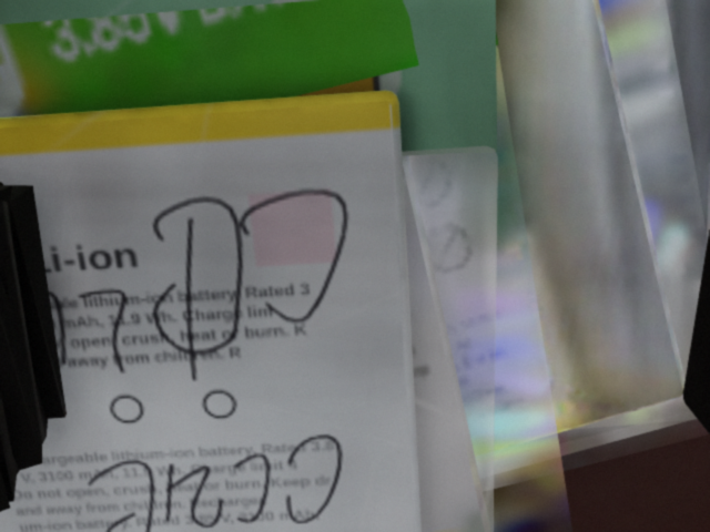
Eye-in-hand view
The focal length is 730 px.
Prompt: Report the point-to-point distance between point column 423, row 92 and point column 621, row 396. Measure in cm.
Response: 5.6

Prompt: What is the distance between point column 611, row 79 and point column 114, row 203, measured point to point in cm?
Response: 6.7

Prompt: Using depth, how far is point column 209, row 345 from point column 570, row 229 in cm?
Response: 5.3

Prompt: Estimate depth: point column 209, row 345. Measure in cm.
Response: 9.8

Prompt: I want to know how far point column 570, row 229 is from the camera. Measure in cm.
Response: 10.3

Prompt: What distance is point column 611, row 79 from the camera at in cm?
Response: 9.7

